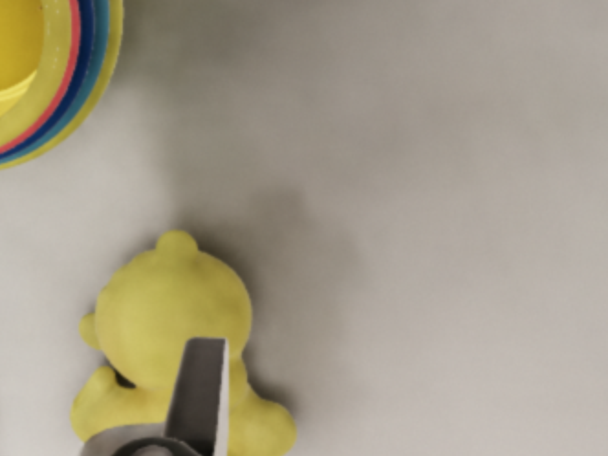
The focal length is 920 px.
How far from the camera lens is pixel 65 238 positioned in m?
0.291

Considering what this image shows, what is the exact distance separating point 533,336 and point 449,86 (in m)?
0.088

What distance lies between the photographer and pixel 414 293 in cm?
30.1

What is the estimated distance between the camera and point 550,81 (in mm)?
282

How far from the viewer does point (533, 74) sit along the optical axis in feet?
0.921

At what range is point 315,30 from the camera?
27.4 cm

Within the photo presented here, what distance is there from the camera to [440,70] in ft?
0.916

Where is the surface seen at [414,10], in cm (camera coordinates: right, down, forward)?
(3.2, -6.4, 27.3)

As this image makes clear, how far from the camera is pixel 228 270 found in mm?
277

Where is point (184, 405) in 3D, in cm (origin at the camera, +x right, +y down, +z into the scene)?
(-1.7, 2.5, 13.1)

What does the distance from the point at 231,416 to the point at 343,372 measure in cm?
4.5

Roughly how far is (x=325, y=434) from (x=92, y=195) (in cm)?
11.4

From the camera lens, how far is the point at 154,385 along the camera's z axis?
0.271 m

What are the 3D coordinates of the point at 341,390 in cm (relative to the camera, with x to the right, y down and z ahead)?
(1.2, 5.5, 31.1)

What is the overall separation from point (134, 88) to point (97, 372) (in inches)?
3.55

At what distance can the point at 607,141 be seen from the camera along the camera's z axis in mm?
288
